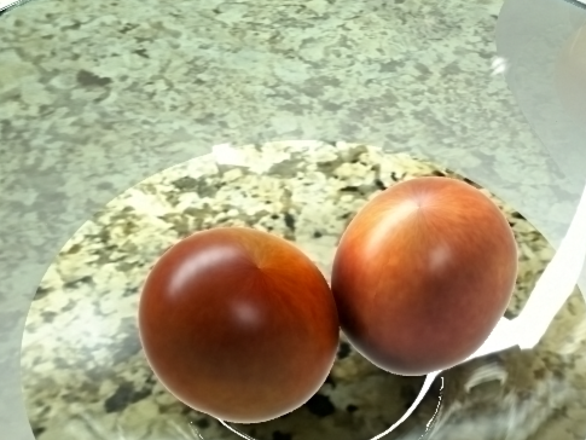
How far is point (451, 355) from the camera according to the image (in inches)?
12.44

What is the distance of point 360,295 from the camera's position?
0.313 meters

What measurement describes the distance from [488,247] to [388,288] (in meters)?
0.038

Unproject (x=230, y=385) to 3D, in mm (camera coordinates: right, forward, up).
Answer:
(-19, 292, -51)

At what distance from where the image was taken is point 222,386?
0.960ft

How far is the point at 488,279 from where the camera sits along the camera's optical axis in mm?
313

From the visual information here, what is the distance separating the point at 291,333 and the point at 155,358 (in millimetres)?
44

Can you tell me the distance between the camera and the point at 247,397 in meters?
0.295

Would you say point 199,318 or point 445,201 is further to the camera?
point 445,201

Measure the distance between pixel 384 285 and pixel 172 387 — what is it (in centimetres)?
7.6

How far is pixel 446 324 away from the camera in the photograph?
1.009ft

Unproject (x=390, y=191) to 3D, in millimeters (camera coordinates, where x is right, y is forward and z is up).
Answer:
(35, 330, 10)

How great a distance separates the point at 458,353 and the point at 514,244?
0.044 metres

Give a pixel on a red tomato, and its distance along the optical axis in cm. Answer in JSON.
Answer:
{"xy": [212, 320], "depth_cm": 29.0}

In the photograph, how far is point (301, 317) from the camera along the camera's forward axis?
30.0 cm

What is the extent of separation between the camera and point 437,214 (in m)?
0.314

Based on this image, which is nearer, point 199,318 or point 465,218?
point 199,318
